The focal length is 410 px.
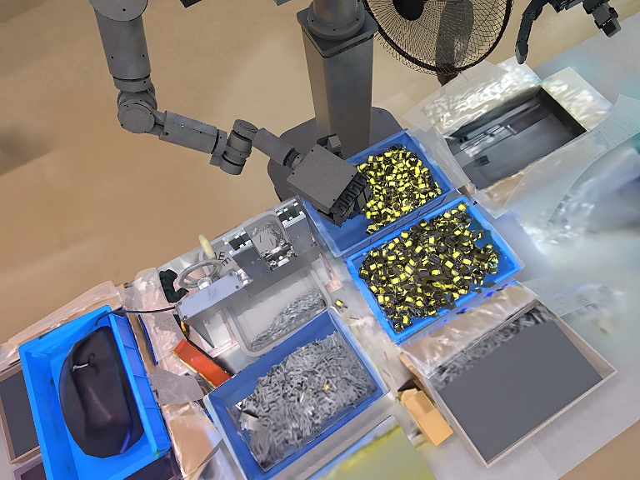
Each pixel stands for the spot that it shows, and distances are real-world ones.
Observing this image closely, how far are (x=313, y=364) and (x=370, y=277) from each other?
247mm

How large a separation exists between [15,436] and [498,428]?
109.8 centimetres

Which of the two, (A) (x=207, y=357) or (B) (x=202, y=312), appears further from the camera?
(A) (x=207, y=357)

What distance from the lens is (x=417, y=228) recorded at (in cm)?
101.0

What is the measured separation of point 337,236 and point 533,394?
59.2cm

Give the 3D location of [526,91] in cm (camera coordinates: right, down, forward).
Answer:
(58.8, -42.4, 116.1)

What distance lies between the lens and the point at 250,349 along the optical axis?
1.022 metres

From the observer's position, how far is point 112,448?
860 mm

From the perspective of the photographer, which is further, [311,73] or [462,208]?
[311,73]

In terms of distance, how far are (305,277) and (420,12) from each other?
766 mm

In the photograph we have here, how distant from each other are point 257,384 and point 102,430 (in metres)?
0.334

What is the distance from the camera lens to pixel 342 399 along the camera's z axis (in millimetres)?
940

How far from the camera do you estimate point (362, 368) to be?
98.9 centimetres

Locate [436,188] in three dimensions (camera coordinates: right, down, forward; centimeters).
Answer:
(31.2, -13.8, 109.3)

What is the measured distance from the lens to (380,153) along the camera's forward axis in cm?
116.3

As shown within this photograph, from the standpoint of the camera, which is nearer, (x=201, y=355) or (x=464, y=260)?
(x=464, y=260)

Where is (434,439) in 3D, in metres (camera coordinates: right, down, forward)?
(0.249, 0.433, 0.884)

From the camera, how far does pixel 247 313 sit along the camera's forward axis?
3.495 ft

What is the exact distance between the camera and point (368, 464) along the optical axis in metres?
0.873

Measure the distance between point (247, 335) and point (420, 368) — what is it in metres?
0.435

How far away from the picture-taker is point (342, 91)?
110.1 centimetres
